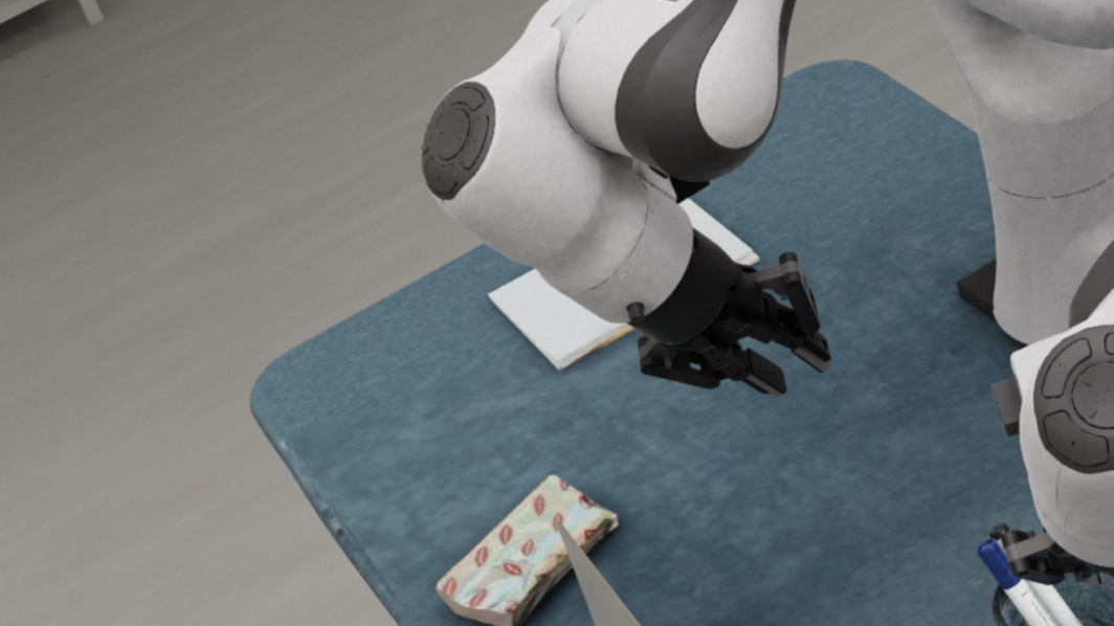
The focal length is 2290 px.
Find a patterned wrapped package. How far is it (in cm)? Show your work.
Pixel: (528, 560)
Edge pixels: (464, 617), (586, 495)
Apparent size = √((586 − 464)² + (617 − 495)²) = 173 px
True size ≈ 14.2 cm
Distance = focal length × true size / apparent size = 2290 × 14.2 / 173 = 188.0 cm
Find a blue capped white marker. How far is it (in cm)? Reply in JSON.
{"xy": [1025, 597], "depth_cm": 150.6}
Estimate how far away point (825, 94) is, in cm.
222.9
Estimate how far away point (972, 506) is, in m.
1.730
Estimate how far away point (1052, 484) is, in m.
1.113
